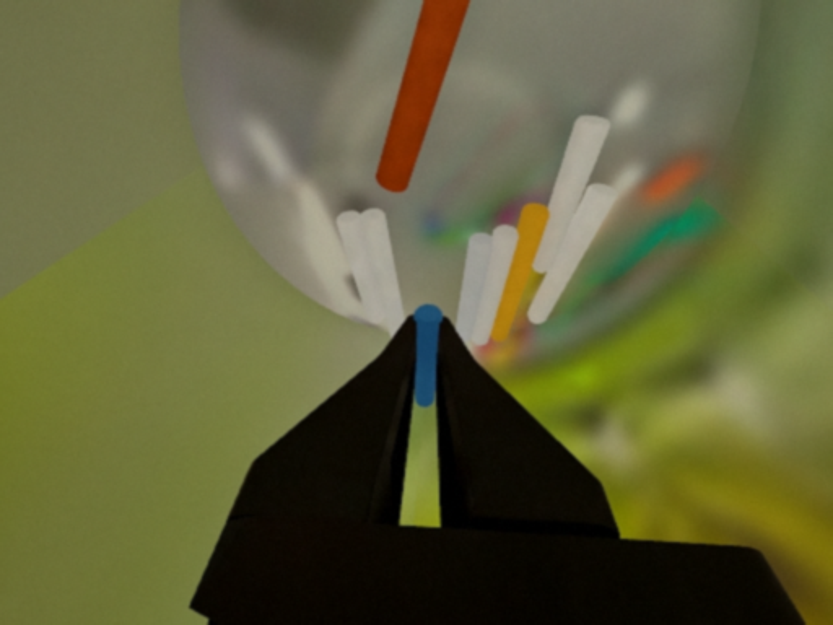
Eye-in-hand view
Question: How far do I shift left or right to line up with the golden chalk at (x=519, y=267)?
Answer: 0.035 m right.

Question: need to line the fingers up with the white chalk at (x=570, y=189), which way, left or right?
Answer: Right.

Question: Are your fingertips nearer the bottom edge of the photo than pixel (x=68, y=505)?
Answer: No.

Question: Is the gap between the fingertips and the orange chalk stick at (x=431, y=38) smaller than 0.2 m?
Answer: Yes.

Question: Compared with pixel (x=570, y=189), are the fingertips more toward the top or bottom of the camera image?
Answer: Bottom.

